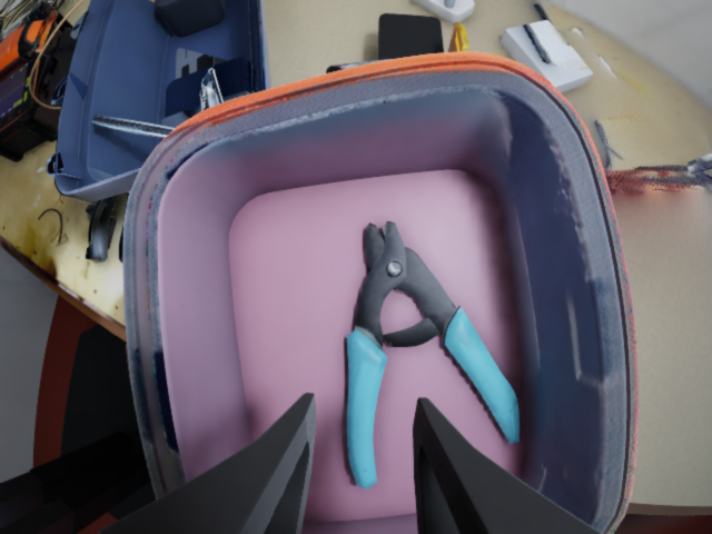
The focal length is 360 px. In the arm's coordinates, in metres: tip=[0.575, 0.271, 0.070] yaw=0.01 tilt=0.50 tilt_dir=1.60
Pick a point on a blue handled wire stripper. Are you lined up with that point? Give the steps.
Blue handled wire stripper: pixel (503, 399)
Where the gripper would land: (366, 372)
Offset right in the image: about 0.073 m
Offset up in the image: about -0.015 m
Image right, in the arm's axes = (cos(yaw), sin(yaw)) = (cos(0.01), sin(0.01)) = (1.000, 0.010)
Image up, in the arm's axes = (-sin(yaw), cos(yaw)) = (-0.010, 1.000)
Move = offset right * image right + offset up * image up = 0.073 * (1.000, 0.010) + (-0.015) * (-0.010, 1.000) = (0.073, -0.014) m
Goal = tip + move = (0.575, 0.271) + (0.073, -0.014) = (0.648, 0.257) m
Distance to move = sqrt(0.073^2 + (-0.014)^2) = 0.074 m
Lined up (within 0.02 m)? 0.074 >= 0.02, so no
